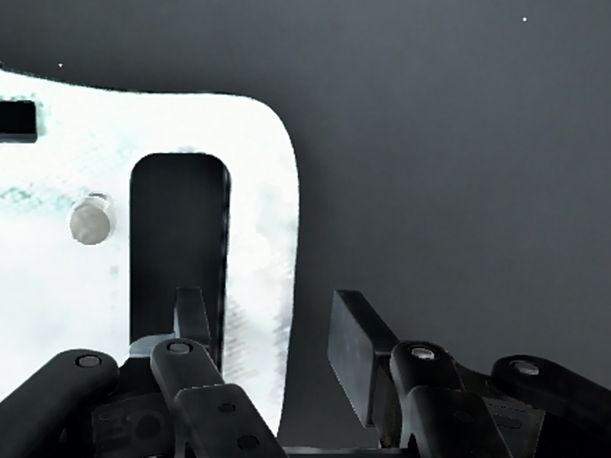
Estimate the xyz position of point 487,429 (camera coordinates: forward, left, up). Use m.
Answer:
(0.098, -0.027, -0.031)

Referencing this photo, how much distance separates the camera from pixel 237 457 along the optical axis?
0.265 ft

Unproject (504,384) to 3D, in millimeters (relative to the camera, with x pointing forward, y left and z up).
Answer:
(128, -37, -31)

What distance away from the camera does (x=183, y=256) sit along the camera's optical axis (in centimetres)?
18.8

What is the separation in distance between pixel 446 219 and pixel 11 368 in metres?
0.144

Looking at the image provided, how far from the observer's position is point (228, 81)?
17.8cm

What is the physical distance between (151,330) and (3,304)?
0.166 feet

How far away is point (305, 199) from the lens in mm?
193

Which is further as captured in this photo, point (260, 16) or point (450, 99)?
point (450, 99)

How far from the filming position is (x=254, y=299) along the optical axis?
0.176 m

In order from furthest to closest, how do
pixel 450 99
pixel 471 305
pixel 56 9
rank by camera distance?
pixel 471 305, pixel 450 99, pixel 56 9

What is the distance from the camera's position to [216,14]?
0.172 m

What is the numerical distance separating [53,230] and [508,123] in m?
0.141

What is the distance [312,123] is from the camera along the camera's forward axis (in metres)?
0.187

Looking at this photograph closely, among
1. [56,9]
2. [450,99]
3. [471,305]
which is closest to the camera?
[56,9]

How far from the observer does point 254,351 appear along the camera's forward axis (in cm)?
18.0

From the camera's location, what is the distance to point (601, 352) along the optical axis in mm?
233

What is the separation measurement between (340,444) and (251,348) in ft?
0.212

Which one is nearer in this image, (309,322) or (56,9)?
(56,9)

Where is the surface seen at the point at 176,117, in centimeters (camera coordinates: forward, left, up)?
(15.7, 3.5, 3.0)

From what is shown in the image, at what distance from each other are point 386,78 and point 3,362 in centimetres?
14.3

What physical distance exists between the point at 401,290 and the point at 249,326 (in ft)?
0.187

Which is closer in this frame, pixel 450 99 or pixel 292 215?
pixel 292 215
